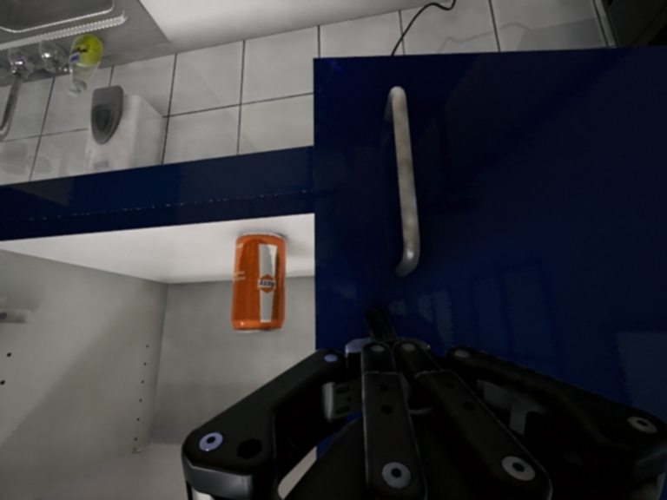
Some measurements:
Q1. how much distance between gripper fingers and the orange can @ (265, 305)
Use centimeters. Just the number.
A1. 17.5

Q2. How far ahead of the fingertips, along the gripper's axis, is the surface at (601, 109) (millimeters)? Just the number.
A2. 55

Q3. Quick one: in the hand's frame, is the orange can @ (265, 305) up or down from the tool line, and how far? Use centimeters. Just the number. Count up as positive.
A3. -4.5

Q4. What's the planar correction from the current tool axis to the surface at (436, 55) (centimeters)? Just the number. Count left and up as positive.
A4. [-5.3, 16.2]

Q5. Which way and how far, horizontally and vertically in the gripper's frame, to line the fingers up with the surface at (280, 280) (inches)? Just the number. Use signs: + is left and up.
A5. [2.8, -1.0]

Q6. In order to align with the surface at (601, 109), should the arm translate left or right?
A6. right

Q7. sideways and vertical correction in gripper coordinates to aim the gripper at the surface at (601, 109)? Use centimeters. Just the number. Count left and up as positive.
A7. [-15.5, 12.3]

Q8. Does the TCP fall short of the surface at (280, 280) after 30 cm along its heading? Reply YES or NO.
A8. NO

